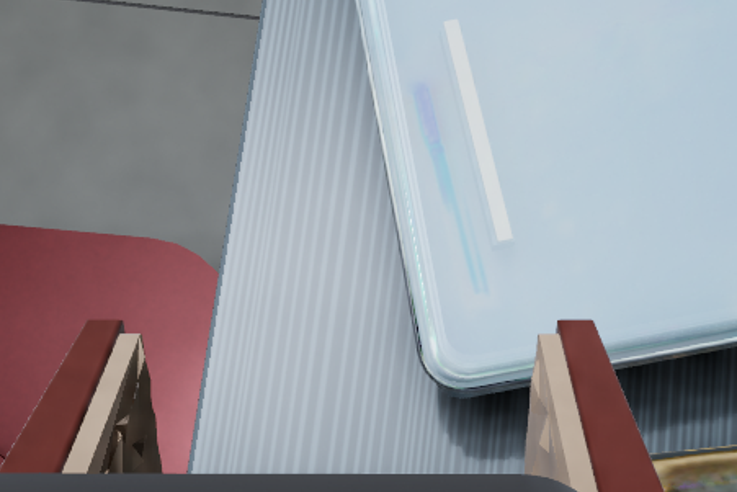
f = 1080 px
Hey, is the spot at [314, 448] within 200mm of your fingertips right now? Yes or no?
Yes.

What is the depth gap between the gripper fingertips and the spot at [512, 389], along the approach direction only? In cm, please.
~11.2cm.

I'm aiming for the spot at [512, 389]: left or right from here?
Right.

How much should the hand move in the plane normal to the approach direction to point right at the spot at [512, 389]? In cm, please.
3.2cm to the right; 7.4cm down.

